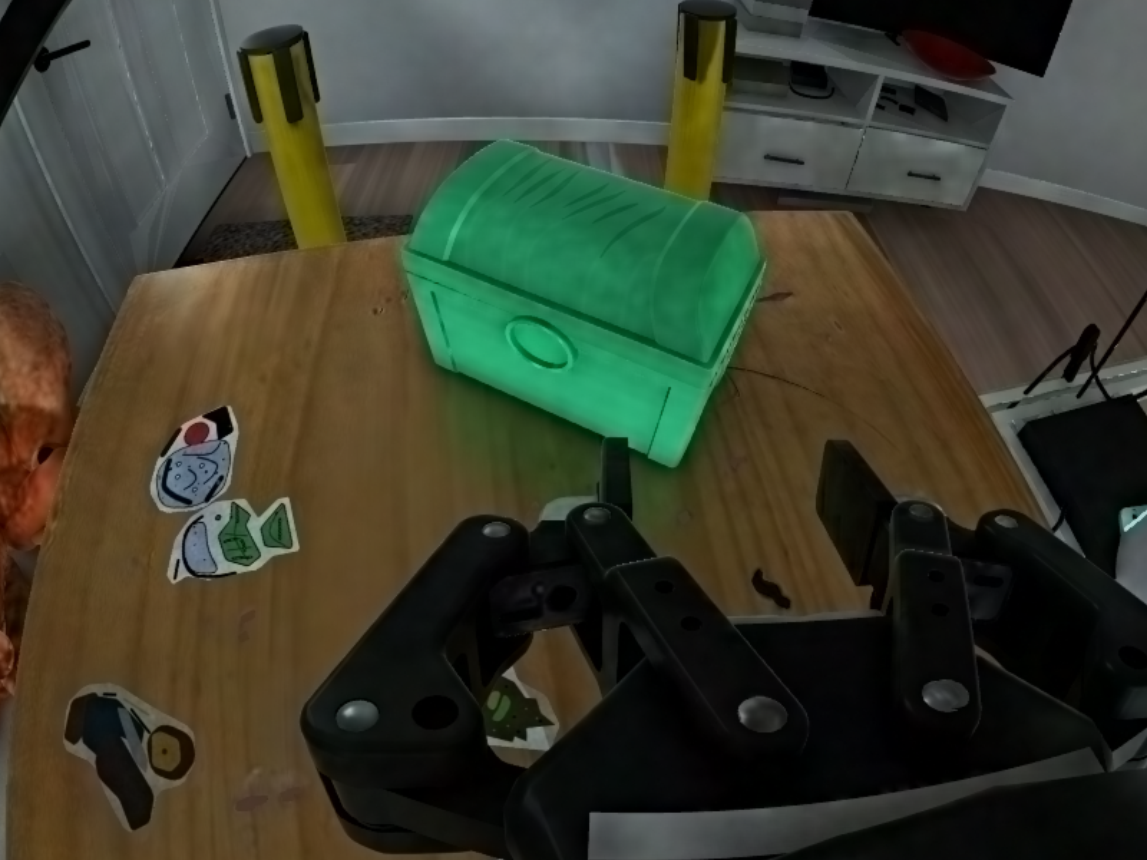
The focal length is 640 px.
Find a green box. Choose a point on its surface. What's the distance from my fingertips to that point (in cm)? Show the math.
Where the fingertips would meet: at (724, 466), depth ≈ 16.6 cm
Green box: at (492, 260), depth ≈ 23.9 cm
Forward = object depth - fingertip depth = 23.9 - 16.6 = 7.3 cm
Right of the fingertips ≈ -7.3 cm
Down from the fingertips ≈ -7.0 cm
Straight-line distance = √(forward² + right² + down²) = √(7.3² + (-7.3)² + (-7.0)²) = 12.5 cm
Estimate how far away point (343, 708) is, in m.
0.069
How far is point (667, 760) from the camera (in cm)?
6.6
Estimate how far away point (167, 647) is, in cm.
20.7
